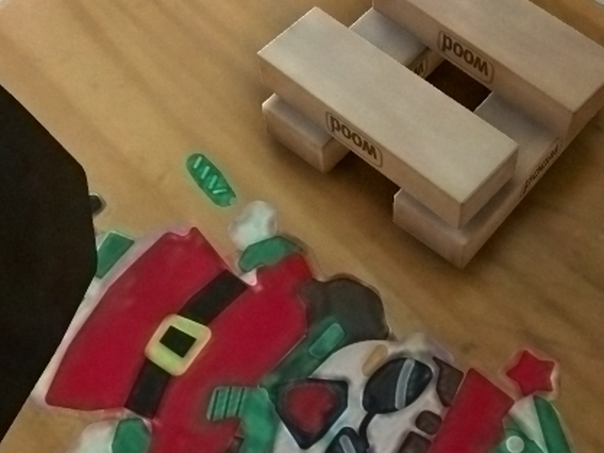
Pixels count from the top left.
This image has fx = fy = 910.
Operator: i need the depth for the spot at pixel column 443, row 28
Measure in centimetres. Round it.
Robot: 26 cm
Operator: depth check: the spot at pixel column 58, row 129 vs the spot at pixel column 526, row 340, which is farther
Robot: the spot at pixel column 58, row 129
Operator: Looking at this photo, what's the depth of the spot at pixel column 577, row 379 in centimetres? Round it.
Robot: 23 cm
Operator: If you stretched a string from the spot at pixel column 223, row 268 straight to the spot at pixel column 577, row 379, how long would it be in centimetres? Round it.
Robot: 10 cm
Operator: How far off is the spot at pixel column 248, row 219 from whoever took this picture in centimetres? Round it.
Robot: 26 cm
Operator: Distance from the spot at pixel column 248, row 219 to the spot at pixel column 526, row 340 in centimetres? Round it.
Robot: 9 cm
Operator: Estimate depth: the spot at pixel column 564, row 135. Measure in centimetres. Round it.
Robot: 25 cm
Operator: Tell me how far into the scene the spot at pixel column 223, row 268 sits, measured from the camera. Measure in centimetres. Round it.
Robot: 26 cm
